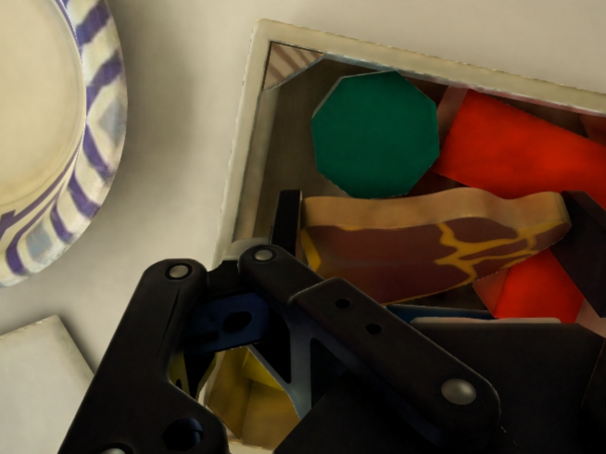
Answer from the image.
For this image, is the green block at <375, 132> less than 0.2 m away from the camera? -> Yes.
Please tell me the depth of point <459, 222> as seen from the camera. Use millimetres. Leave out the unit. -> 146
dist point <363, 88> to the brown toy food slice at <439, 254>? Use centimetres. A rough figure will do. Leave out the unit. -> 6
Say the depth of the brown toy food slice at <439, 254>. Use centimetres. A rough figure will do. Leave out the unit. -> 16
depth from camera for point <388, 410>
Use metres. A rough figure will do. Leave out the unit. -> 0.08
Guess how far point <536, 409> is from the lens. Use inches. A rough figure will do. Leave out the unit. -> 3
